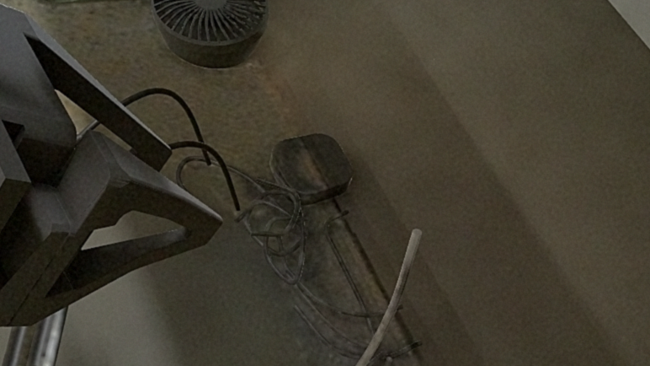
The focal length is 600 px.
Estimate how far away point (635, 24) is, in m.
1.639
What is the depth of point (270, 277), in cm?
93.2
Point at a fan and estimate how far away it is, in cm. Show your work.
Pixel: (189, 0)
Edge pixels: (153, 16), (268, 16)
Size in the image = 268 - 153 = 115 px
Physical size: about 20.1 cm
Depth = focal length * physical size / size in the image = 600 * 20.1 / 115 = 104.9 cm
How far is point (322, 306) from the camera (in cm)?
93.4
